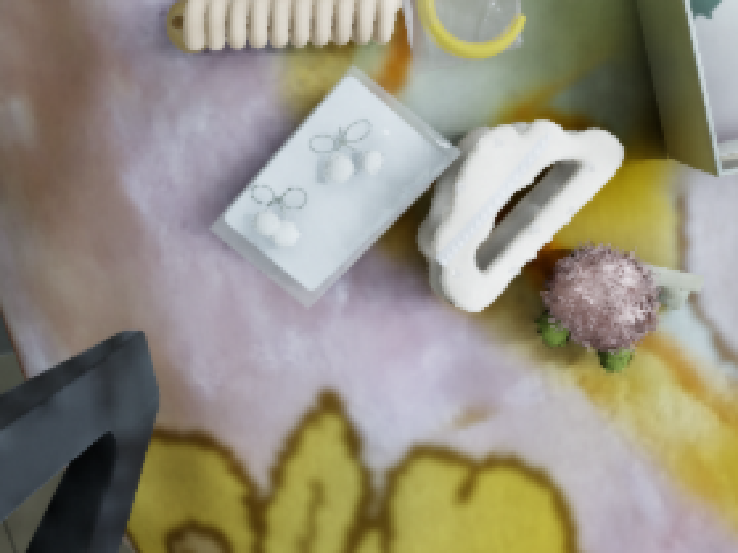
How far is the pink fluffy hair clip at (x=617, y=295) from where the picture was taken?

~24.4 centimeters

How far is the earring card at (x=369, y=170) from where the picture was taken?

~24.5 centimeters

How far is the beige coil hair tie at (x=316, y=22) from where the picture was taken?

~23.6 centimeters

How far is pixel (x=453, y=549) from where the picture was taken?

~29.3 centimeters

